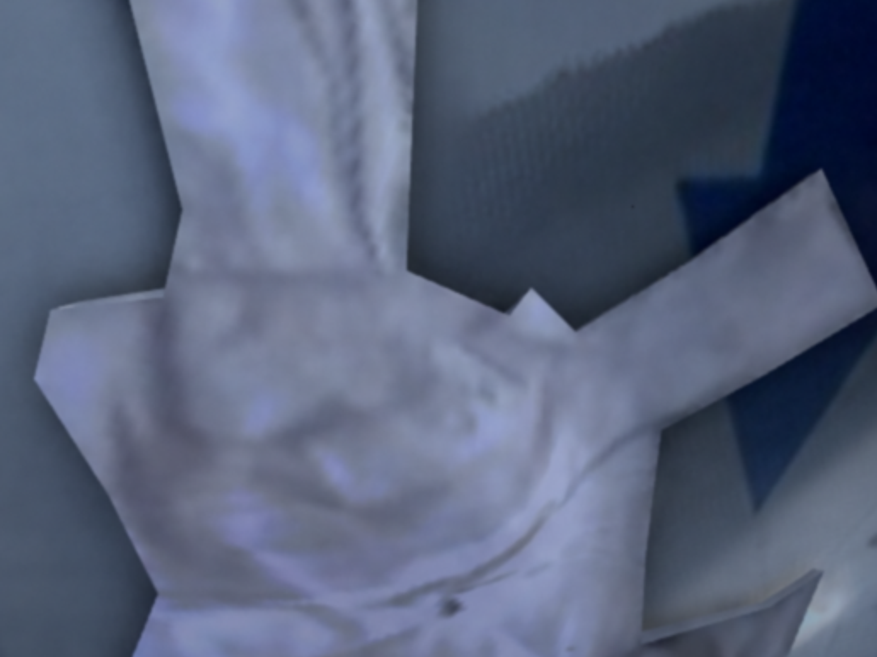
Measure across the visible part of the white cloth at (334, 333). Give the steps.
Physical size ≈ 14.8 cm
Edge pixels: (44, 333), (832, 333)
Apparent size = 832 - 44 = 788 px
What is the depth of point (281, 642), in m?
0.113
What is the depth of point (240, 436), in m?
0.093
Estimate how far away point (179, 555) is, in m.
0.103
